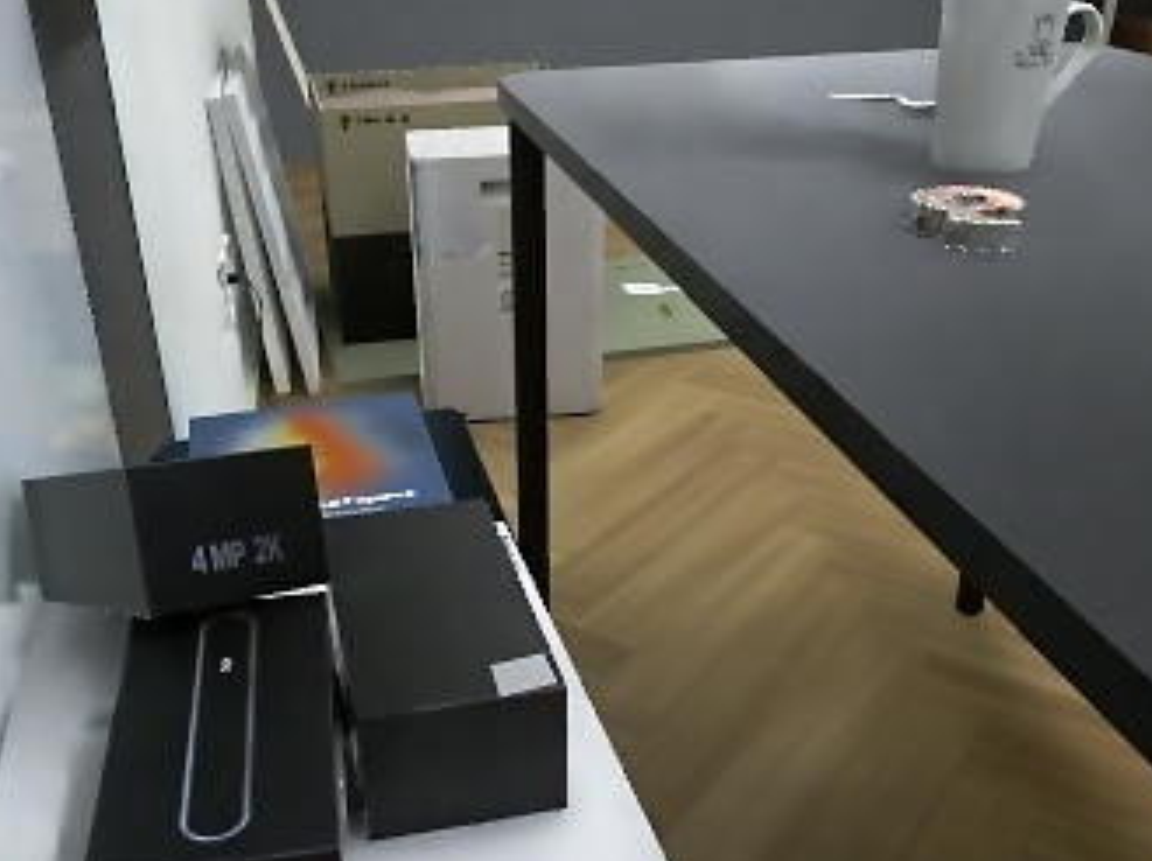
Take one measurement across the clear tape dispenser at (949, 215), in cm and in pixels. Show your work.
True span ≈ 7.3 cm
Edge pixels: (907, 211), (1022, 222)
Span in the image = √((1022 - 907)² + (222 - 211)²) = 116 px
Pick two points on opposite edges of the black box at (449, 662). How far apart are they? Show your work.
True span ≈ 10.4 cm
Edge pixels: (340, 681), (549, 646)
Span in the image = √((549 - 340)² + (681 - 646)²) = 212 px
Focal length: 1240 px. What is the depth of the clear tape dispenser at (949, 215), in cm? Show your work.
Depth = focal length · true span / span in the image = 1240 · 7.3 / 116 = 78.0 cm
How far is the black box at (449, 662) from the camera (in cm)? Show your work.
Depth = focal length · true span / span in the image = 1240 · 10.4 / 212 = 60.8 cm
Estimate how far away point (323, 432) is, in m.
1.085
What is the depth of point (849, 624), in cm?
174.8
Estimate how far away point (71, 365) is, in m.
0.952
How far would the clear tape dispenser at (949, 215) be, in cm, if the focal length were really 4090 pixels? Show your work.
Depth = focal length · true span / span in the image = 4090 · 7.3 / 116 = 257.4 cm
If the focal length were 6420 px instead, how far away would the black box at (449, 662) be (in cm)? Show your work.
Depth = focal length · true span / span in the image = 6420 · 10.4 / 212 = 314.9 cm
